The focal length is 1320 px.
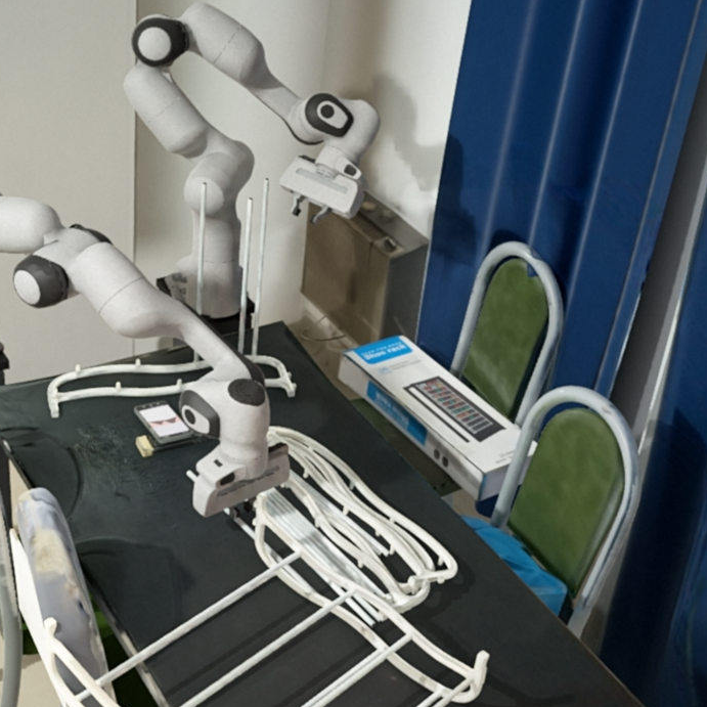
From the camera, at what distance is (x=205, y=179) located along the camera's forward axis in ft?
9.420

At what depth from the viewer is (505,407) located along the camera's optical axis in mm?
3228

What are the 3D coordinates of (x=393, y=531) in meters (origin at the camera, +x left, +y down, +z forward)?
(-0.075, 0.336, 2.486)

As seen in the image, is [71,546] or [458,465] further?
[458,465]

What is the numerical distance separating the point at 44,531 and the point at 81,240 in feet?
2.112

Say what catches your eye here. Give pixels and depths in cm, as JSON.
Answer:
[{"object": "chair", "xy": [496, 350], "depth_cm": 324.0}]

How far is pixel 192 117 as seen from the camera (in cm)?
290.7

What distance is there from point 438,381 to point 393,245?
456 mm

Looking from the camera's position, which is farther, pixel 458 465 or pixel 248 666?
pixel 458 465

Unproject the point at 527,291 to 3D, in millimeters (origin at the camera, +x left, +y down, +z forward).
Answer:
(-413, -148, 3126)

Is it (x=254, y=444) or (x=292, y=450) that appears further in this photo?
(x=292, y=450)

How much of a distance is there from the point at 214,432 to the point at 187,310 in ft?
0.819

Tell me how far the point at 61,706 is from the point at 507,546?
0.968 meters

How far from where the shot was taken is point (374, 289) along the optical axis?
143.75 inches

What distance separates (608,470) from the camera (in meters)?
2.597

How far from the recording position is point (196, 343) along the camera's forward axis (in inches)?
98.58

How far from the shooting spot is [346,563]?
246.0cm

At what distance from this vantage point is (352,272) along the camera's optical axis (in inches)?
147.13
